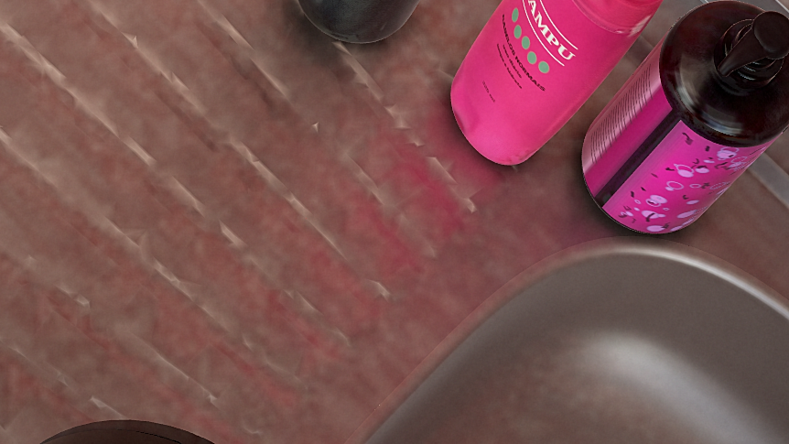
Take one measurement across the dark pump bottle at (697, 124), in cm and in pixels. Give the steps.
Physical size ≈ 7.0 cm
Edge pixels: (638, 66), (744, 171)
Apparent size = √((744 − 638)² + (171 − 66)²) = 149 px
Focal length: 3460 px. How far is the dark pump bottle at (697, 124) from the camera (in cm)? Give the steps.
Distance from the camera = focal length × physical size ÷ apparent size = 3460 × 7.0 ÷ 149 = 162.6 cm
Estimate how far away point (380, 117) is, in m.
1.70
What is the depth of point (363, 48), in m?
1.71
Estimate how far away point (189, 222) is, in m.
1.66
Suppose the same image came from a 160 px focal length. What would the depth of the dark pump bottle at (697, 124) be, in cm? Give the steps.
Distance from the camera = focal length × physical size ÷ apparent size = 160 × 7.0 ÷ 149 = 7.5 cm
